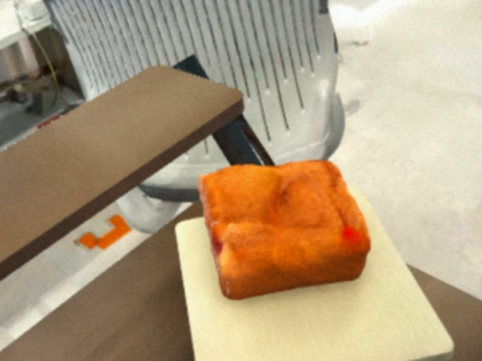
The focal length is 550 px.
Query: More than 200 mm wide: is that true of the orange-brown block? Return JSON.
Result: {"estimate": false}
